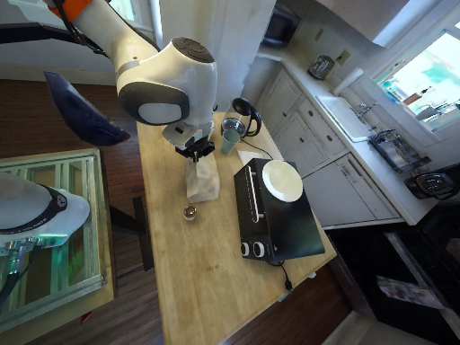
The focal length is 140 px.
The white plate at (290, 188) measures 17.1 cm across.
The Euclidean distance from the dish rack at (398, 166) to the electric glass kettle at (238, 111) measures 151.8 cm.
